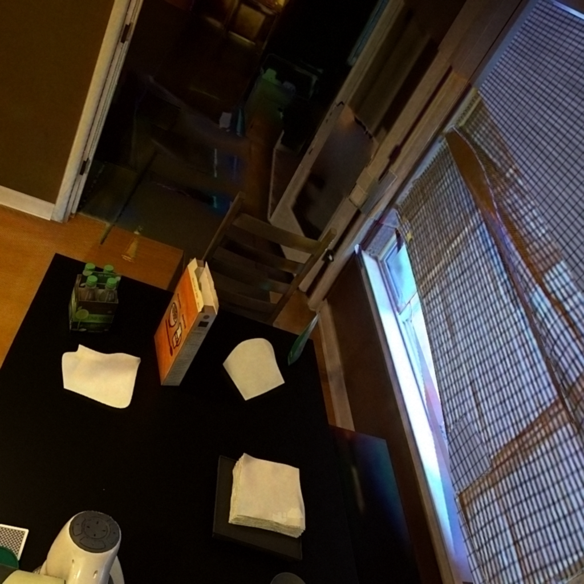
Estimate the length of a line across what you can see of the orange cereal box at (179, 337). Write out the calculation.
Physical span ≈ 33.5 cm
Edge pixels: (160, 379), (209, 273)
Span in pixels = √((209 − 160)² + (379 − 273)²) = 117 px
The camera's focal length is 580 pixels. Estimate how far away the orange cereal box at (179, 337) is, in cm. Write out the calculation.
Depth = focal length × physical span ÷ span in pixels = 580 × 33.5 ÷ 117 = 166.1 cm
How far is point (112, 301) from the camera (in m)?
1.64
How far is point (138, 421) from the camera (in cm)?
150.7
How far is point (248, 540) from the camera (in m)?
1.35
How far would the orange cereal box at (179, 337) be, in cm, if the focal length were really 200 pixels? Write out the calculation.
Depth = focal length × physical span ÷ span in pixels = 200 × 33.5 ÷ 117 = 57.3 cm
